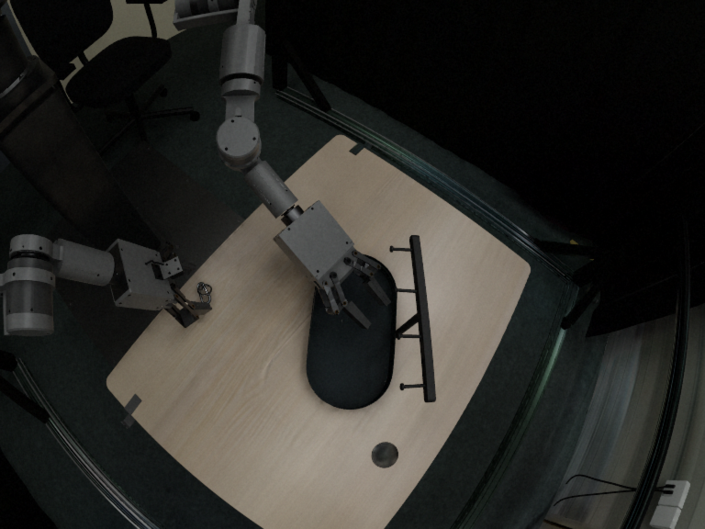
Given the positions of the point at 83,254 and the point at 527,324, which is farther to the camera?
the point at 527,324

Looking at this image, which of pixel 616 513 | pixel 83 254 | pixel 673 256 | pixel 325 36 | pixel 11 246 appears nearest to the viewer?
pixel 11 246

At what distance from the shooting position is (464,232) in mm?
759

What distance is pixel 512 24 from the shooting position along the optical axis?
97.6 centimetres

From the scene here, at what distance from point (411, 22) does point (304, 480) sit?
1662 mm

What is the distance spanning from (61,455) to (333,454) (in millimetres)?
1302

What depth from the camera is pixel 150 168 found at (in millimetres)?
954

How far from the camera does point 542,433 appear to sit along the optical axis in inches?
46.93

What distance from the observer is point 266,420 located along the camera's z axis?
0.55 metres

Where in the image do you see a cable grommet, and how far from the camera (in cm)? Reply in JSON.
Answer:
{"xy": [390, 454], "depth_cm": 54.8}

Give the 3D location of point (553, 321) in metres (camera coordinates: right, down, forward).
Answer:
(0.972, 0.278, 1.412)

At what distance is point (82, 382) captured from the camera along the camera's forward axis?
1.00 metres

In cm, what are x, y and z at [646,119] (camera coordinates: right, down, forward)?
(116.2, -57.1, 87.6)

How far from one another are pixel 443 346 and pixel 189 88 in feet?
6.51

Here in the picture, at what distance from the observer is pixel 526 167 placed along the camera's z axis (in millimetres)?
1493

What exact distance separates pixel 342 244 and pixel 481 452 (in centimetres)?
112.6

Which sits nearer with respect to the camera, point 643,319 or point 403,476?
point 403,476

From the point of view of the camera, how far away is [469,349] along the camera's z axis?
2.132ft
